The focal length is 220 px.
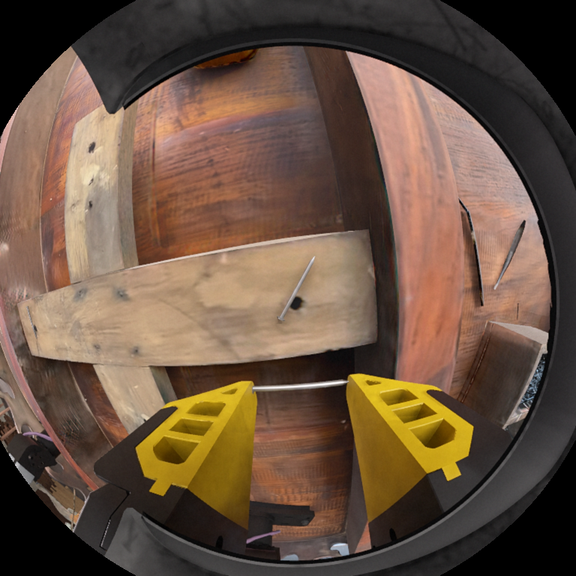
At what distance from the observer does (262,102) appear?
164 millimetres

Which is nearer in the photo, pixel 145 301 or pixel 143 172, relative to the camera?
pixel 145 301

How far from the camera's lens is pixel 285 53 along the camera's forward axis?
151 millimetres

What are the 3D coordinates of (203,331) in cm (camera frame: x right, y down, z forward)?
(-5.5, 2.8, 13.8)

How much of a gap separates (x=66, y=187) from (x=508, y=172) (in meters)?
0.512

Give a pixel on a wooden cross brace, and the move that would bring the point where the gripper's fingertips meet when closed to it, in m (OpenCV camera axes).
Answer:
(183, 319), offset (-0.075, -0.023, 0.047)

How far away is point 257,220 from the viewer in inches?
7.31

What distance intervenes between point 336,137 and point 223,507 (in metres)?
0.222

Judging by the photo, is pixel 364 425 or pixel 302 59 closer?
pixel 364 425

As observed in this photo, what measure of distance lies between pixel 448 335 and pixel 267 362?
159 mm

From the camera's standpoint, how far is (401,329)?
11.1 centimetres

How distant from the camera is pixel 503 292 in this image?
198 millimetres

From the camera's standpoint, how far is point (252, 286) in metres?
0.134

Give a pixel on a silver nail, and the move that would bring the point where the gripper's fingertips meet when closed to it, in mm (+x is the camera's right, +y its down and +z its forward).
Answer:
(337, 382), offset (15, -4, -4)

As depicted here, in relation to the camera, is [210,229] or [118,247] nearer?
[118,247]

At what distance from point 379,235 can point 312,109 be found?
150mm

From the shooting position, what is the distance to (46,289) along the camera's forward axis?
0.641ft

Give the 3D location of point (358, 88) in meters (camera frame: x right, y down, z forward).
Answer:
(0.041, -0.116, 0.090)

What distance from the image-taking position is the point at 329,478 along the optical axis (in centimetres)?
24.4
